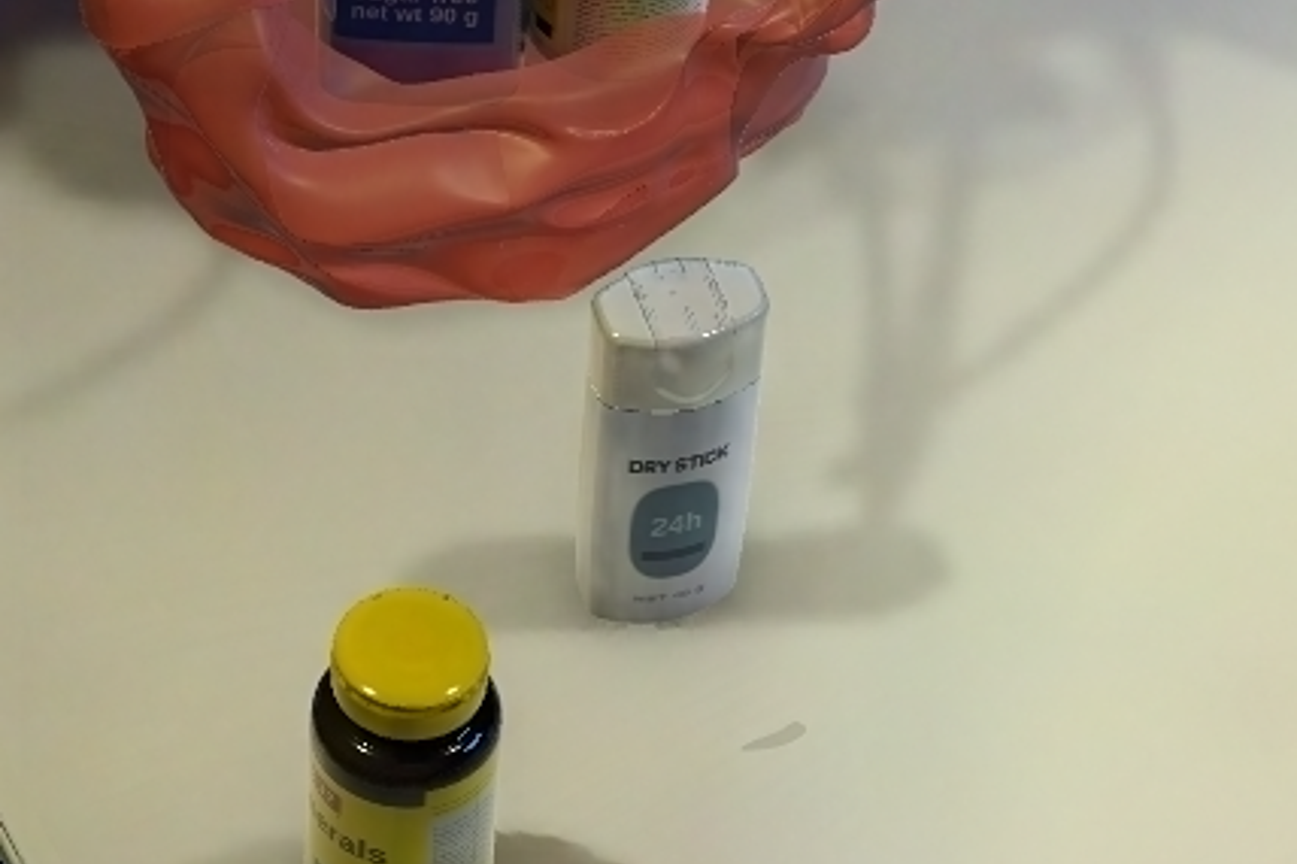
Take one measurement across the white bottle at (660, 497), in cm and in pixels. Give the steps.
Actual size ≈ 4.8 cm
Endpoints: (576, 491), (747, 504)
Size in the image = √((747 − 576)² + (504 − 491)²) = 171 px
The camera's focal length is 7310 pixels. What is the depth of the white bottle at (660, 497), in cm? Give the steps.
Distance from the camera = focal length × actual size ÷ size in the image = 7310 × 4.8 ÷ 171 = 205.2 cm
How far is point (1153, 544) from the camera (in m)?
2.07
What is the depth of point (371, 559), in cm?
203.7
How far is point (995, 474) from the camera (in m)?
2.08
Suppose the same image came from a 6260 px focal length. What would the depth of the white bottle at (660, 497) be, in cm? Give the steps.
Distance from the camera = focal length × actual size ÷ size in the image = 6260 × 4.8 ÷ 171 = 175.7 cm
